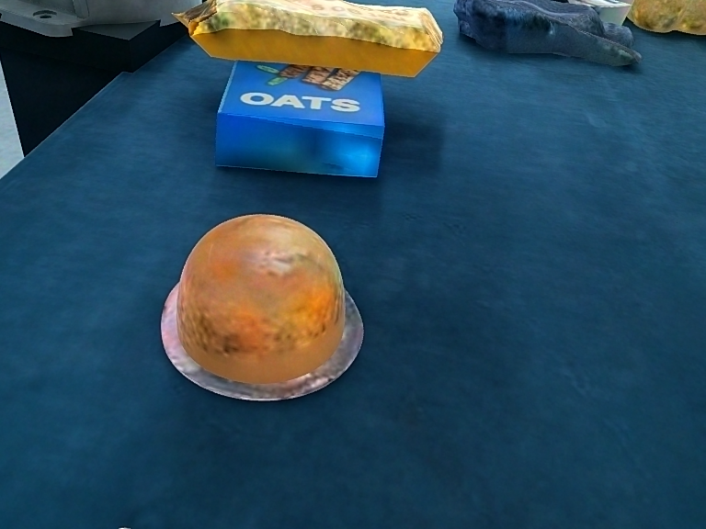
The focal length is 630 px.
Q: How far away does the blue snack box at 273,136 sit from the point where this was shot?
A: 37.7 cm.
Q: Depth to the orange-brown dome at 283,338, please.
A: 25.1 cm.
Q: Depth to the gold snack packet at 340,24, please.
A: 41.6 cm.
